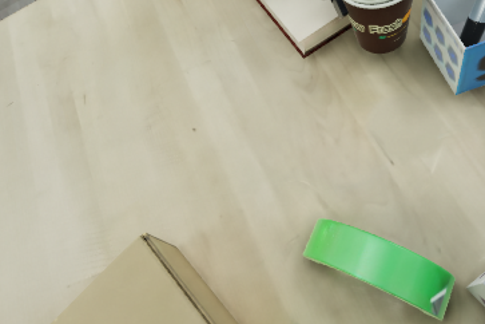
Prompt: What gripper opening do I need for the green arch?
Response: About 41 millimetres.

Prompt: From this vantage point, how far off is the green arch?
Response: Approximately 408 millimetres.

